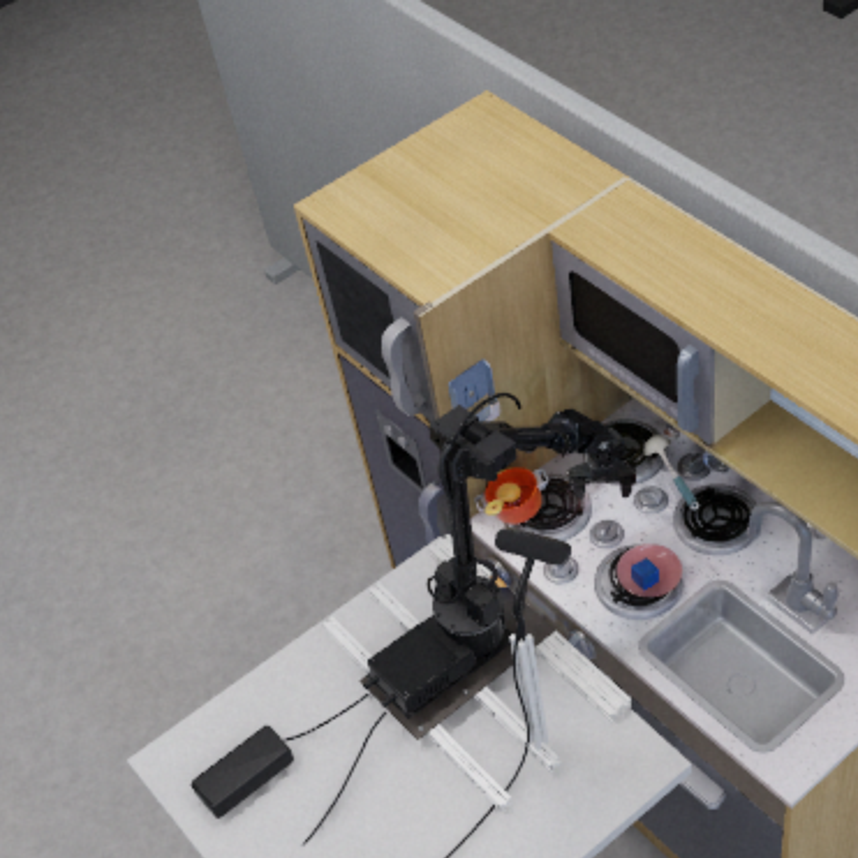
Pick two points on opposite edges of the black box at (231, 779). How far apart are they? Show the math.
Physical size ≈ 13.1 cm
Opposite edges: (202, 802), (283, 740)
Apparent size = √((283 − 202)² + (802 − 740)²) = 102 px
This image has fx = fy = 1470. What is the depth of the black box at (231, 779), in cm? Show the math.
Depth = focal length × physical size / apparent size = 1470 × 13.1 / 102 = 188.8 cm
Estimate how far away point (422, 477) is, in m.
2.38
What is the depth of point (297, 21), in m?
2.84
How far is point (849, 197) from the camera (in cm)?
366.0
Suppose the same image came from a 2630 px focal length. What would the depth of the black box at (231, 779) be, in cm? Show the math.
Depth = focal length × physical size / apparent size = 2630 × 13.1 / 102 = 337.8 cm
